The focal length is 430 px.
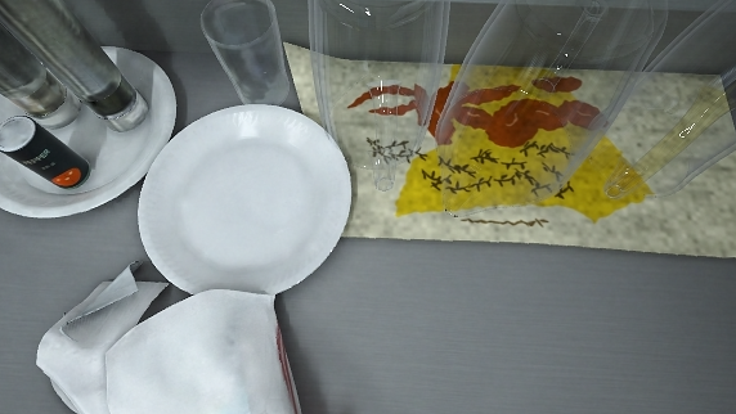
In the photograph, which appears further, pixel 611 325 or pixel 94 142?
pixel 94 142

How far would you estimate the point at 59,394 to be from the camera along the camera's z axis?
0.387 meters

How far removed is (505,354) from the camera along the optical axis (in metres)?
0.417

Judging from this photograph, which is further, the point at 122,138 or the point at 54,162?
the point at 122,138

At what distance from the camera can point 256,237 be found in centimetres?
45.2

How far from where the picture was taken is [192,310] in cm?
38.1

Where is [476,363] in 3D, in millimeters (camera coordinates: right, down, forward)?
(101, 145, 414)

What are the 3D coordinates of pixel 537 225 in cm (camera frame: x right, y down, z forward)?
(17.6, 1.9, 45.8)

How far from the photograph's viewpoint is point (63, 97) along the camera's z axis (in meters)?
0.478

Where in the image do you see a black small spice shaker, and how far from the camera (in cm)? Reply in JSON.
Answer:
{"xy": [26, 144], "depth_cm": 39.1}

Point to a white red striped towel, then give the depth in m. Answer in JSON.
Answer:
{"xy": [233, 368], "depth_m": 0.364}

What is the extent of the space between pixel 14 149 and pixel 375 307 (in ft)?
1.207

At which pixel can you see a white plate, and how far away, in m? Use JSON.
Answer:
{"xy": [264, 163], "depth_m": 0.482}

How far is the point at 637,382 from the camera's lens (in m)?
0.409

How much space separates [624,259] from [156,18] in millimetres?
580

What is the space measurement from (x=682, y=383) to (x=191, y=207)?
1.657 feet

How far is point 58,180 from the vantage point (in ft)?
1.469

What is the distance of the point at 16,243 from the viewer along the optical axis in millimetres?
452

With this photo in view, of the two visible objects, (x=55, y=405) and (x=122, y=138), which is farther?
(x=122, y=138)

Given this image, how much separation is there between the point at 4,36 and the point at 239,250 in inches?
11.91
